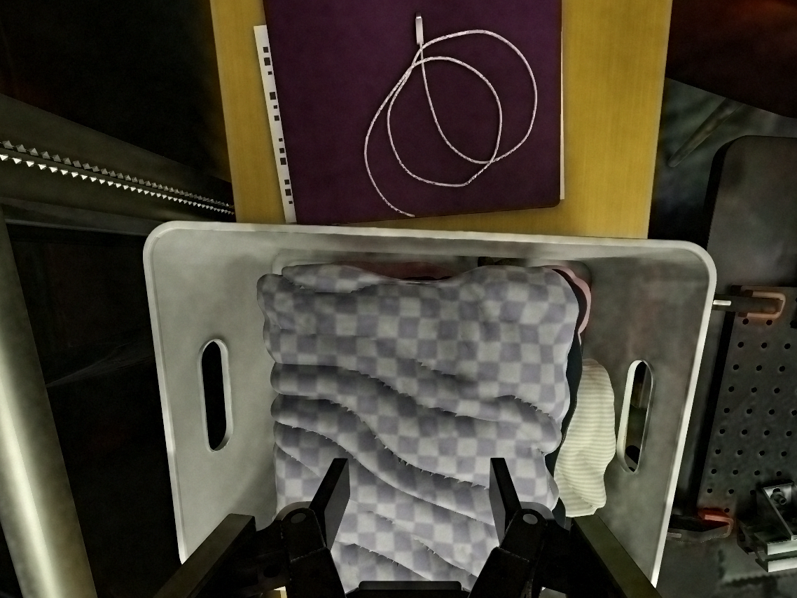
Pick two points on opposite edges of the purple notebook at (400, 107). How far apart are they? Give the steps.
Actual span ≈ 30.4 cm
Edge pixels: (267, 110), (563, 105)
Span in pixels = √((563 − 267)² + (110 − 105)²) = 296 px
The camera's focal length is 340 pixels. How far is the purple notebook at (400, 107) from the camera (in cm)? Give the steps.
Distance = focal length × actual span ÷ span in pixels = 340 × 30.4 ÷ 296 = 34.9 cm
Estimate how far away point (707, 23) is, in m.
0.467
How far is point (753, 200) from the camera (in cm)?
34.8
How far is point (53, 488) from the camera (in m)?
0.256
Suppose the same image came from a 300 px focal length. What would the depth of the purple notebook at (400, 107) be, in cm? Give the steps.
Distance = focal length × actual span ÷ span in pixels = 300 × 30.4 ÷ 296 = 30.8 cm
